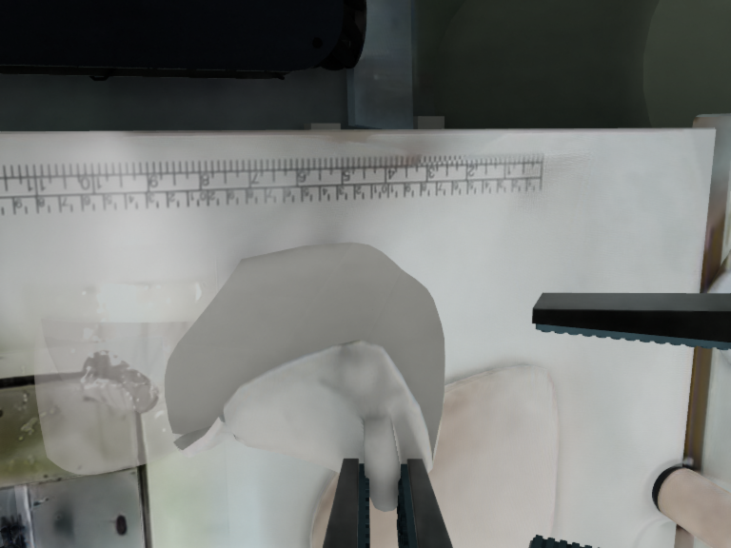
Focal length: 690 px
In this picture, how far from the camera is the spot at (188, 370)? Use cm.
27.9 cm

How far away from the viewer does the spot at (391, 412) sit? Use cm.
20.2 cm

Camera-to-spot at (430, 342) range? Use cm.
28.9 cm

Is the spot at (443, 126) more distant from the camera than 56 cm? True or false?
true

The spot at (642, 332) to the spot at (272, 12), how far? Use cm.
70.1 cm

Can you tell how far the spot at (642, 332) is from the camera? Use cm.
20.3 cm

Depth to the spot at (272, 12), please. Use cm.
79.8 cm

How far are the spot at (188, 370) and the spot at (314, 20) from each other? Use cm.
63.5 cm

